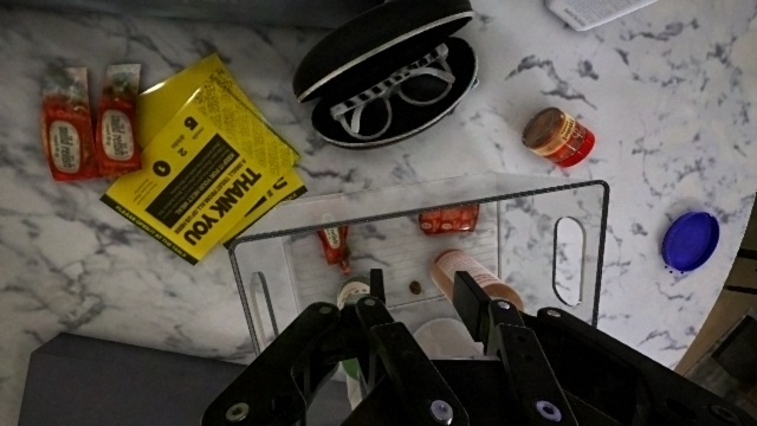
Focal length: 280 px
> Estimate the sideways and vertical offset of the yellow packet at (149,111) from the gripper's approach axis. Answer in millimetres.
221 mm to the left and 113 mm up
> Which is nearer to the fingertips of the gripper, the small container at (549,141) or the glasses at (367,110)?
The glasses
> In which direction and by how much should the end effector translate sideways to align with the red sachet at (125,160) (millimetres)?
241 mm to the left
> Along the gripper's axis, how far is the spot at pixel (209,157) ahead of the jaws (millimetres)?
112 mm
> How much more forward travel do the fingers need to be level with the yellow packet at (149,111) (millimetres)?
107 mm
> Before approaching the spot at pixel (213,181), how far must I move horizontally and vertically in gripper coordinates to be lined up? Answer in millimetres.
176 mm to the left and 51 mm up
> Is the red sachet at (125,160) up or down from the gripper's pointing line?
Up
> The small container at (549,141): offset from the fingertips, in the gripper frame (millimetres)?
150 mm to the right, 89 mm up and 122 mm forward
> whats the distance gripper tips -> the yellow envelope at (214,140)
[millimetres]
223 mm
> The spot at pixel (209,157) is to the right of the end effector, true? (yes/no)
No
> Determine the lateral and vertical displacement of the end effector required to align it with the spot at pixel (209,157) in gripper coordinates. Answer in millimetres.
177 mm to the left and 73 mm up
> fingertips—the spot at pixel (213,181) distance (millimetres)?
216 mm
